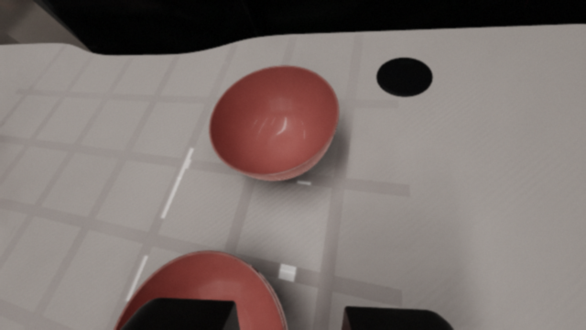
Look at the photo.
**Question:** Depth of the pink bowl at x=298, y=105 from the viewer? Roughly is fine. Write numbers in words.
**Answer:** twenty-four centimetres

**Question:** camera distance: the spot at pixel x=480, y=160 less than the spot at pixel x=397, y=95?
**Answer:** yes

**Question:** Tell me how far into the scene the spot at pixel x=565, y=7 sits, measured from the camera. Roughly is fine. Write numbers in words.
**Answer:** forty-four centimetres

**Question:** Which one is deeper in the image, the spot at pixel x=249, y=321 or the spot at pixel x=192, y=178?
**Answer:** the spot at pixel x=192, y=178

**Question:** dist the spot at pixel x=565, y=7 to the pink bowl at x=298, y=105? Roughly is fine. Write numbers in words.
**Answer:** sixty-three centimetres

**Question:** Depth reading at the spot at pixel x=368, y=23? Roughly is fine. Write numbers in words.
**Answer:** fifty-five centimetres

